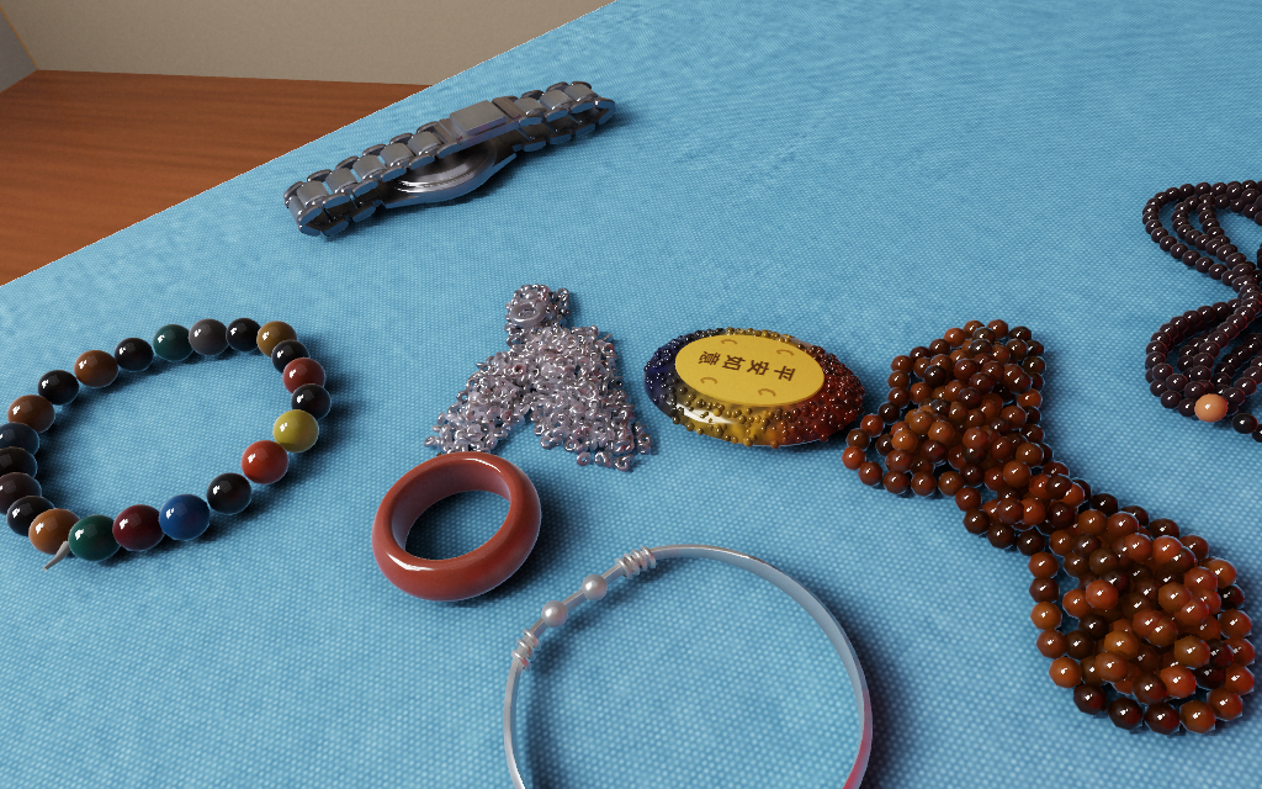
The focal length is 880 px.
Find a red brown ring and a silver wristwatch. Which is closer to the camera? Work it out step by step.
Red brown ring: at (487, 568), depth: about 13.9 cm
Silver wristwatch: at (465, 136), depth: about 23.1 cm
Compare the depths: 13.9 < 23.1
Closer: red brown ring
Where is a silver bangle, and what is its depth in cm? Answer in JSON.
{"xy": [836, 635], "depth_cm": 12.6}
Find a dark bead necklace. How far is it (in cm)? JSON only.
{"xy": [1213, 397], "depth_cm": 14.6}
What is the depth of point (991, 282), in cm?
18.3
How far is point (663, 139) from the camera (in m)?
0.241
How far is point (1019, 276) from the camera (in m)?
0.183
